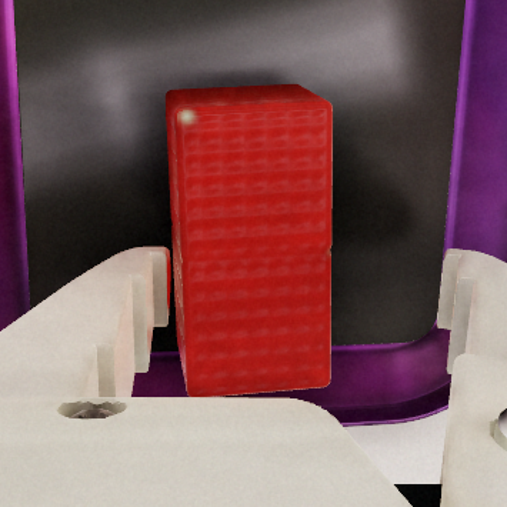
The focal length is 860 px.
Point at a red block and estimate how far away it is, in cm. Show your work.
Pixel: (242, 189)
Edge pixels: (247, 85), (262, 392)
Apparent size = sqrt((262 - 247)^2 + (392 - 85)^2) = 307 px
Real size: about 4.2 cm
Distance from the camera = focal length * real size / apparent size = 860 * 4.2 / 307 = 11.8 cm
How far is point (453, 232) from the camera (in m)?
0.139
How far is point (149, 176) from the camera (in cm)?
12.9
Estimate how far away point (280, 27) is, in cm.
12.5
